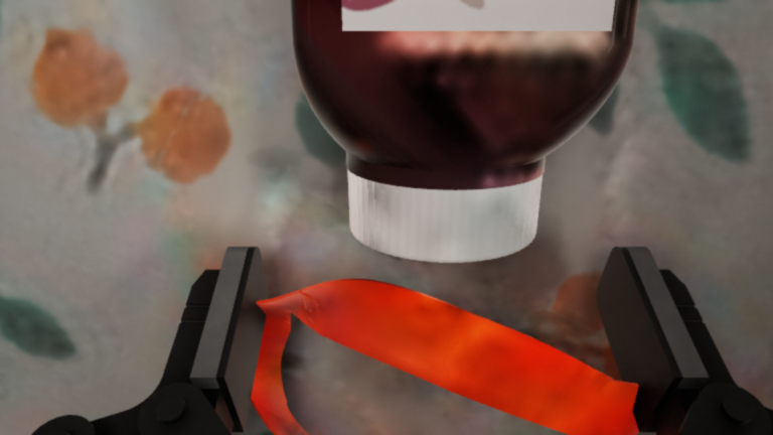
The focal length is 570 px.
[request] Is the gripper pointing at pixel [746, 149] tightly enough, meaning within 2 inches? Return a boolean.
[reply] false
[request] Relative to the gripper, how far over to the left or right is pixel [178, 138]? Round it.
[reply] 3 inches to the left
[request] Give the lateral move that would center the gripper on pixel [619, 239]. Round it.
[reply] 2 inches to the right
